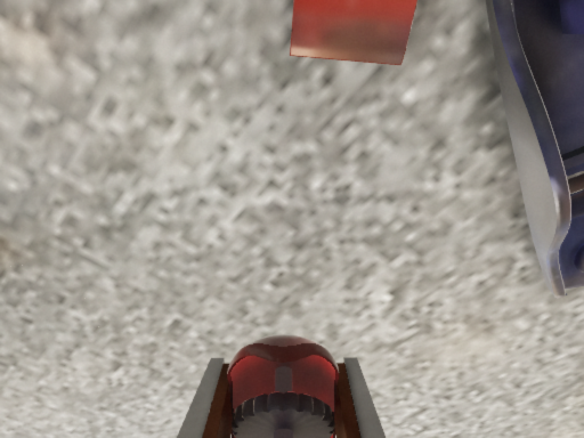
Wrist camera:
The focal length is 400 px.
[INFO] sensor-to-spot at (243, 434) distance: 96 mm.
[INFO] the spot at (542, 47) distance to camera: 104 mm.
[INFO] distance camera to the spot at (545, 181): 108 mm.
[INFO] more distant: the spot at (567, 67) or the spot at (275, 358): The spot at (567, 67).
